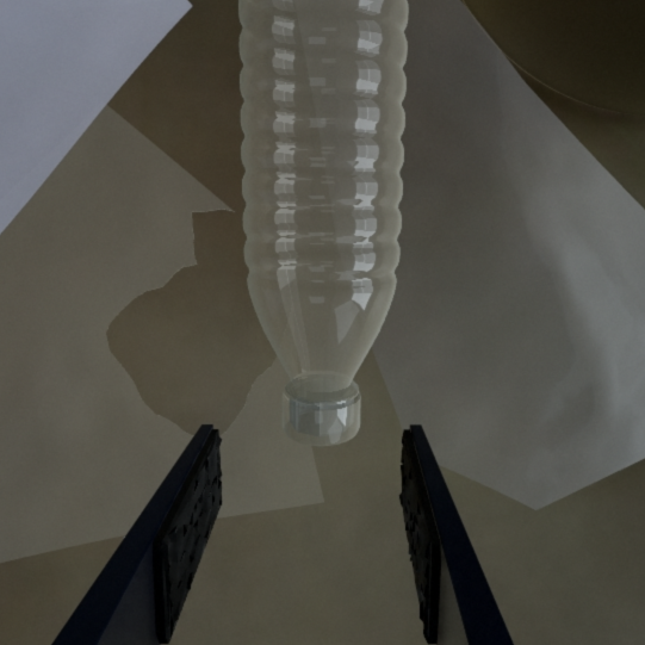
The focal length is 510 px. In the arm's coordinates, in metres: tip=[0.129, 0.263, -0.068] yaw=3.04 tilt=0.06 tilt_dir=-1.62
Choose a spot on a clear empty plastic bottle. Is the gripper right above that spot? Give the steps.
Clear empty plastic bottle: pixel (305, 191)
Where the gripper would land: (316, 429)
Offset right in the image ≈ -0.002 m
Offset up in the image ≈ 0.084 m
Image right, in the arm's axes = (cos(yaw), sin(yaw)) = (cos(3.04), sin(3.04)) = (-0.995, 0.101)
Image up, in the arm's axes = (-sin(yaw), cos(yaw)) = (-0.101, -0.995)
Move = offset right * image right + offset up * image up = -0.002 * (-0.995, 0.101) + 0.084 * (-0.101, -0.995) = (-0.006, -0.084) m
Target = tip + move = (0.129, 0.263) + (-0.006, -0.084) = (0.123, 0.179) m
Length of the move = sqrt((-0.006)^2 + (-0.084)^2) = 0.084 m
Lined up (within 0.02 m)? 0.084 >= 0.02, so no
